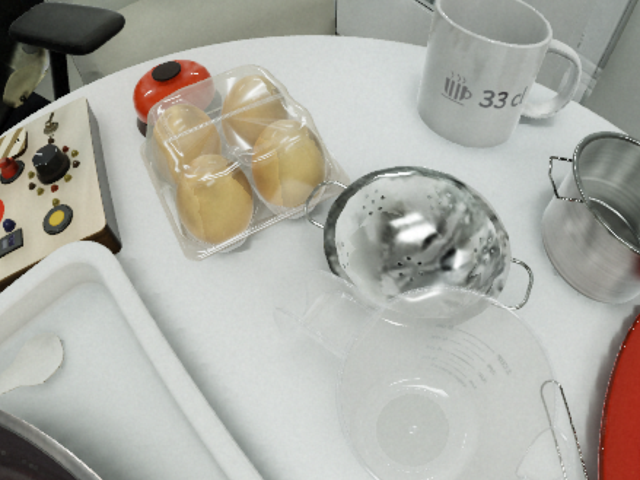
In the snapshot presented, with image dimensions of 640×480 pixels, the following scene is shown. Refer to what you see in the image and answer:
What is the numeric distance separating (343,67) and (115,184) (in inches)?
8.27

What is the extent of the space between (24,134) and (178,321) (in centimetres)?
21.0

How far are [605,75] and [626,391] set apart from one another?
3.618 ft

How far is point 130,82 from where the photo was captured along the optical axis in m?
0.380

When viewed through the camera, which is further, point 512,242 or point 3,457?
point 512,242

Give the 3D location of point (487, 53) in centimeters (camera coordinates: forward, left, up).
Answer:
(25.2, -10.1, 11.7)

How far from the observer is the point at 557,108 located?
316 millimetres

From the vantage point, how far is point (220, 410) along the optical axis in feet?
0.742

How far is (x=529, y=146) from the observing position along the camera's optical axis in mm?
327

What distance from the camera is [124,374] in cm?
23.2

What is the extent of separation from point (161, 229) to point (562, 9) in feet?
3.032

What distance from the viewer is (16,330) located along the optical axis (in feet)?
0.792

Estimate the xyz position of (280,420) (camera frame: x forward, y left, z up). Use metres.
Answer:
(0.223, 0.021, -0.094)

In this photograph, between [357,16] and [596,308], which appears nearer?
[596,308]

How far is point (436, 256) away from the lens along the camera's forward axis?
0.266 meters

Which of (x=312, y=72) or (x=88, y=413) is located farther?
(x=312, y=72)

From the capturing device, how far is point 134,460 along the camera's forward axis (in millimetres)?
206
